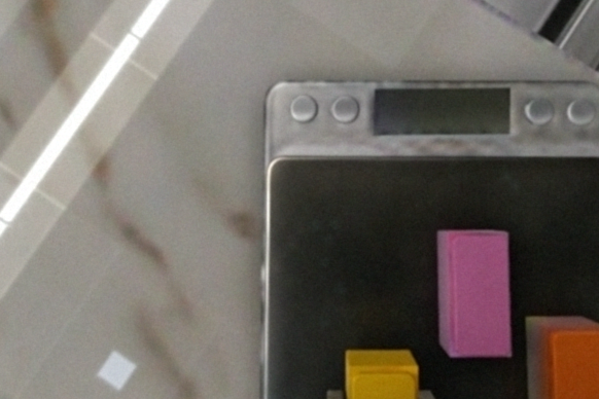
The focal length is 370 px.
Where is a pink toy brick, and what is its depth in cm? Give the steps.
Location: (470, 304)
Edges: (473, 230), (475, 356)
Size in pixels = sqrt((475 - 473)^2 + (356 - 230)^2) = 126 px
Actual size: about 3.1 cm
Distance = focal length * actual size / size in pixels = 370 * 3.1 / 126 = 9.1 cm
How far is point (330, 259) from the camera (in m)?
0.104
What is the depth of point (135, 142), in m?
0.125
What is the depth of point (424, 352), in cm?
10.3
